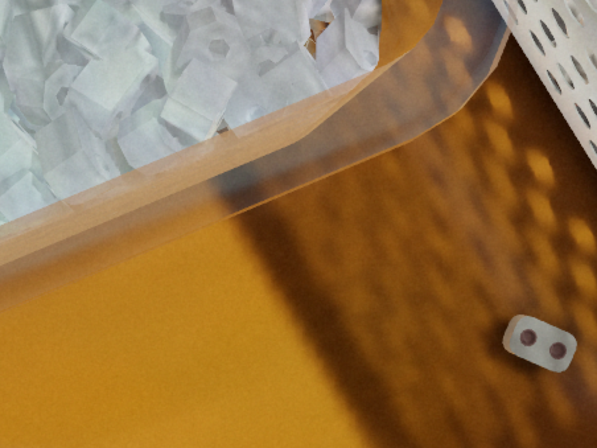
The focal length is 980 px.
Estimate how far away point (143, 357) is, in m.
0.261
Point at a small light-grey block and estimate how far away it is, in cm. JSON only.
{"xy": [532, 344], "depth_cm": 25.5}
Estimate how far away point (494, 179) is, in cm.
26.5
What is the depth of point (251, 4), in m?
0.166
